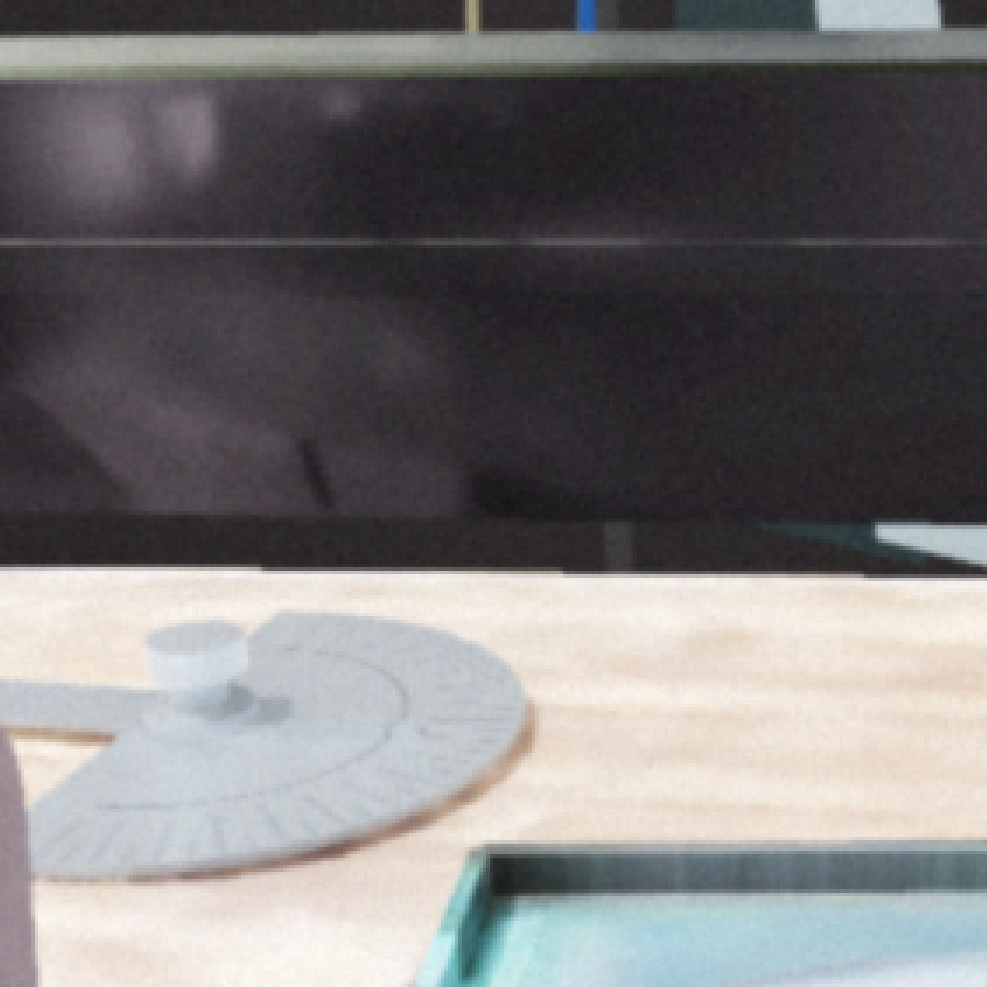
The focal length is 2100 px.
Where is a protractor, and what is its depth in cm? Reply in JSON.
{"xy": [414, 726], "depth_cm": 29.2}
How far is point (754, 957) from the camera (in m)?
0.229
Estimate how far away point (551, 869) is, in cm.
24.3
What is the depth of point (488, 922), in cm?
23.8
